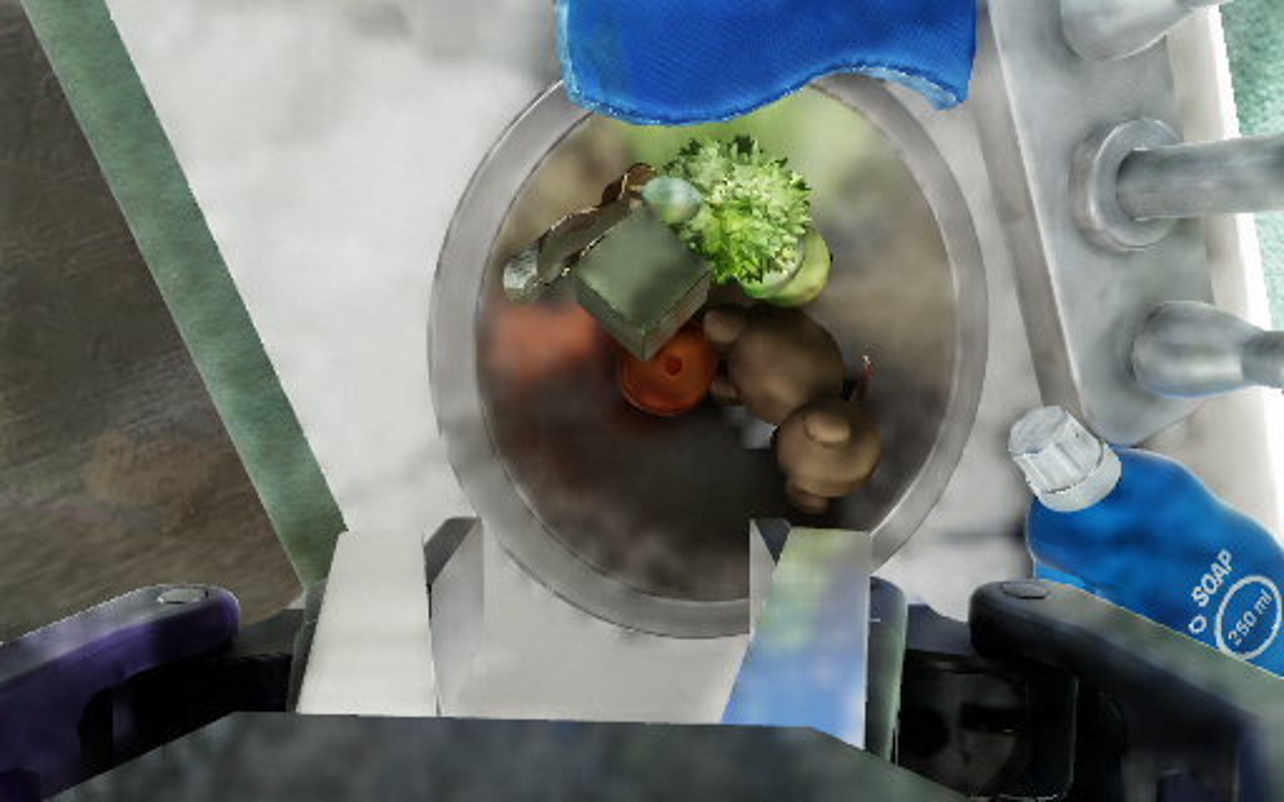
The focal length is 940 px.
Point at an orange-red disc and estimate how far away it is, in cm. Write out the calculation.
Pixel: (640, 382)
Endpoints: (619, 386), (715, 356)
Span in pixels = √((715 - 619)² + (386 - 356)²) = 101 px
Actual span ≈ 3.3 cm
Depth = focal length · actual span / span in pixels = 940 · 3.3 / 101 = 30.7 cm
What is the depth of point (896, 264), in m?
0.29
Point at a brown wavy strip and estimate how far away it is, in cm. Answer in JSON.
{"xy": [520, 276], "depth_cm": 26.1}
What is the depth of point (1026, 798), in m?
0.10
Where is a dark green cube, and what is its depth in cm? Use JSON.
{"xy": [650, 286], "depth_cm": 26.8}
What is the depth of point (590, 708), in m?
0.25
